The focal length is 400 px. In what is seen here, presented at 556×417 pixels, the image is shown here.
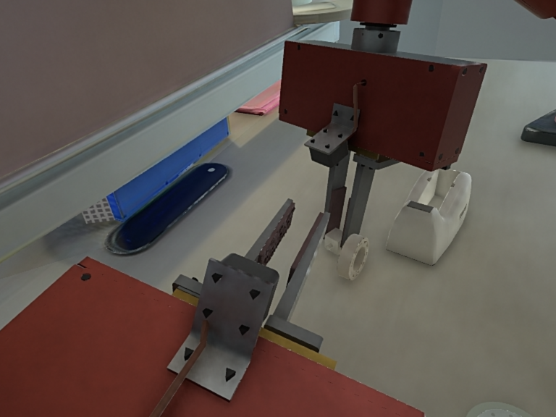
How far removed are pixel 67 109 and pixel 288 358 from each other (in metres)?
0.291

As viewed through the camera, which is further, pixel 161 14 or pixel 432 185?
pixel 432 185

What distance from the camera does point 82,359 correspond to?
5.91 inches

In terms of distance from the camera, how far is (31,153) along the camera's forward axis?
1.029ft

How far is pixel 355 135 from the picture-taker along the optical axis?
0.340 metres

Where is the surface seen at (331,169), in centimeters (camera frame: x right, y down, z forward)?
(4.9, -3.7, 38.2)

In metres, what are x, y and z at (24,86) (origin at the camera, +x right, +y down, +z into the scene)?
(-0.196, -0.094, 0.298)

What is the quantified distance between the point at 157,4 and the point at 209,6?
0.087 m

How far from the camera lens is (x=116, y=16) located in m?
0.359

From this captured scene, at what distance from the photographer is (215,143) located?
62.4 cm

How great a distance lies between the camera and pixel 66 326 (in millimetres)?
159

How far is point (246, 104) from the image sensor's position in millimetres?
736

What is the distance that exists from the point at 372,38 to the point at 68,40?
9.66 inches

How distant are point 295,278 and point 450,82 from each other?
0.171m

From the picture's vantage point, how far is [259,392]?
0.151 metres

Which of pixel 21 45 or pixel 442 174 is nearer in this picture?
pixel 21 45

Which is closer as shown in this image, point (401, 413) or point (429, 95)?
point (401, 413)
